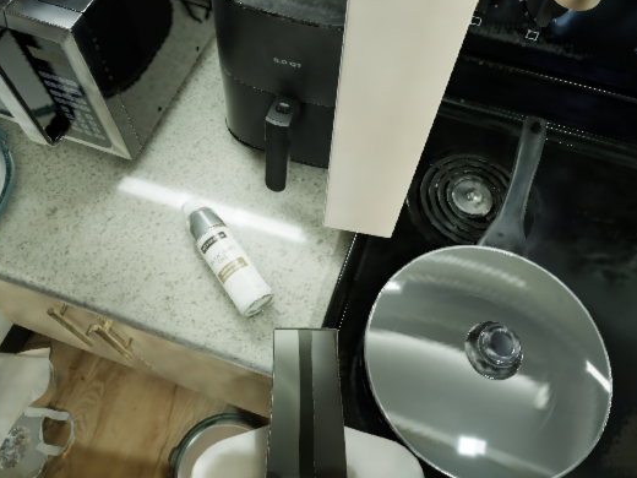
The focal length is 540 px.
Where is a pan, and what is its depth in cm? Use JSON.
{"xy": [504, 231], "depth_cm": 66.7}
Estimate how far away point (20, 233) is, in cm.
80.7
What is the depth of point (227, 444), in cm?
8.7
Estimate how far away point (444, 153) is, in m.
0.806
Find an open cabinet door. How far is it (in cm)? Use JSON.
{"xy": [390, 85], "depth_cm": 9.7}
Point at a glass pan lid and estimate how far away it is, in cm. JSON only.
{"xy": [537, 407], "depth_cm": 55.5}
